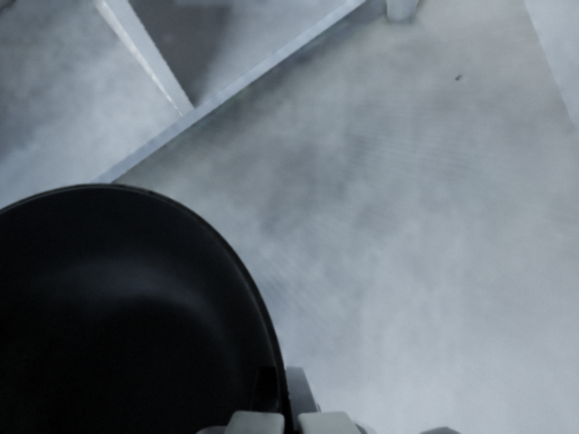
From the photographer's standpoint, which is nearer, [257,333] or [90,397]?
[257,333]

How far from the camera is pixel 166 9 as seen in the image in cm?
25.0

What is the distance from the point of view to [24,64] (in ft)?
0.841

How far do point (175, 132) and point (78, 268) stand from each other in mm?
96

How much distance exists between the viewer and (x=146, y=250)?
0.517 ft

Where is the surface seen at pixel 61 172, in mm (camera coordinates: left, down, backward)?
(143, -28, -197)

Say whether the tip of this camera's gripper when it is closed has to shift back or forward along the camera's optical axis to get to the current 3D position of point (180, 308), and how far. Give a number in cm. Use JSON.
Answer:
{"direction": "forward", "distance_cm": 5.9}

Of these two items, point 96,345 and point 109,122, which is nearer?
point 96,345

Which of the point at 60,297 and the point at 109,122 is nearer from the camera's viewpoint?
the point at 60,297

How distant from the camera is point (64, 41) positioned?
25.9 cm

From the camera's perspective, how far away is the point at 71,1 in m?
0.285

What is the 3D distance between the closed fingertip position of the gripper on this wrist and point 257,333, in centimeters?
3.1

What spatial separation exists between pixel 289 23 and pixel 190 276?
0.173 metres

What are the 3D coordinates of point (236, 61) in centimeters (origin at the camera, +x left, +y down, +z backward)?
(3.5, -10.0, -20.9)

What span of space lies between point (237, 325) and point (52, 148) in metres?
0.175

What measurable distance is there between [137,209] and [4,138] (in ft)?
0.566

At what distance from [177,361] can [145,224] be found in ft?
0.223

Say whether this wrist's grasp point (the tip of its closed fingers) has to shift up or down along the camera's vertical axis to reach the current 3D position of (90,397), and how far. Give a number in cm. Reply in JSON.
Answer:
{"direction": "down", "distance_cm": 2.8}

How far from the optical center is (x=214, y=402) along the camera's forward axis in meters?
0.145

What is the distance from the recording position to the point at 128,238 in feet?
0.503

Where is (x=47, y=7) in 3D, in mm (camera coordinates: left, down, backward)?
(223, -193, -289)

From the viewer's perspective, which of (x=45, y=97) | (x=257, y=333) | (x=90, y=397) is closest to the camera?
(x=257, y=333)

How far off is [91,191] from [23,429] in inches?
4.81

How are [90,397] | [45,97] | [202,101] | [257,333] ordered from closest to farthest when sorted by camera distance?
[257,333] < [90,397] < [202,101] < [45,97]

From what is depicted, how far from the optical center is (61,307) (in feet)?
0.535

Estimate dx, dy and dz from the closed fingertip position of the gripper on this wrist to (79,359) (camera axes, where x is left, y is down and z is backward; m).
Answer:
(0.106, 0.013, -0.057)

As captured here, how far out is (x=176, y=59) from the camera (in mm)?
221
